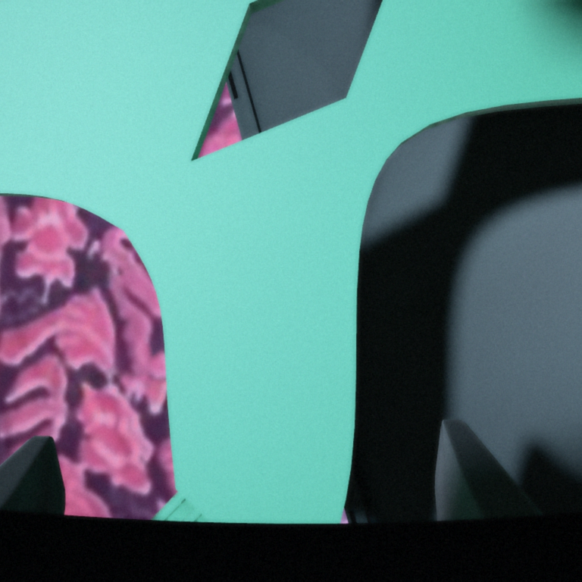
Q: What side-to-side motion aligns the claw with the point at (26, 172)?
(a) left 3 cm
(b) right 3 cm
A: a
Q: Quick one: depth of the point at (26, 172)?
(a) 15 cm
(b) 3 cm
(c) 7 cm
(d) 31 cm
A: a
